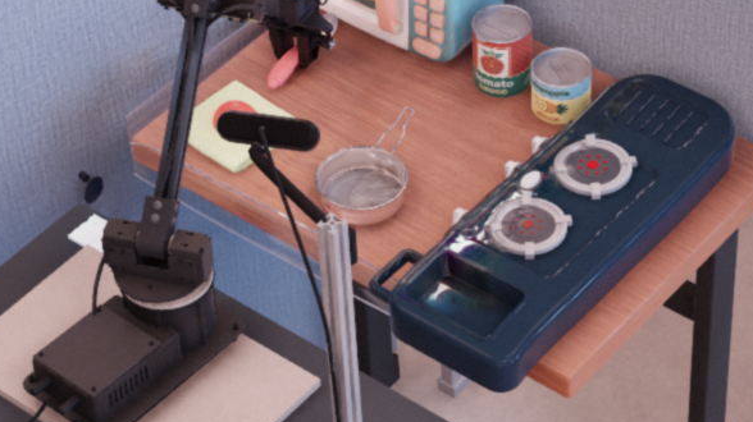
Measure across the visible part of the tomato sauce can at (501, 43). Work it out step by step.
True size ≈ 10.3 cm
Edges: (501, 4), (501, 96)
Size in the image = 96 - 4 = 92 px
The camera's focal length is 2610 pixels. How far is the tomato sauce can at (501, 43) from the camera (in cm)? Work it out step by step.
Depth = focal length * true size / size in the image = 2610 * 10.3 / 92 = 292.2 cm
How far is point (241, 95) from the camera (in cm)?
290.0
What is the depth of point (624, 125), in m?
2.785
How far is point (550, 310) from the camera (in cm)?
258.6
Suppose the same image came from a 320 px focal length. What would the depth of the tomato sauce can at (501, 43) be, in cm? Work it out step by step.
Depth = focal length * true size / size in the image = 320 * 10.3 / 92 = 35.8 cm
